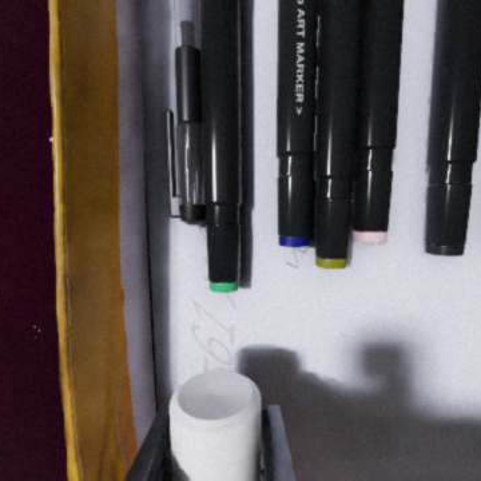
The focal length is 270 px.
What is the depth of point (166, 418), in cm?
8.6
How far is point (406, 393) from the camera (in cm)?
12.3
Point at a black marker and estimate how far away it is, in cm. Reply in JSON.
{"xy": [302, 86], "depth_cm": 9.6}
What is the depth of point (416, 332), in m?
0.120
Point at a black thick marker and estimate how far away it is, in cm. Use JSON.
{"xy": [460, 100], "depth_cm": 9.5}
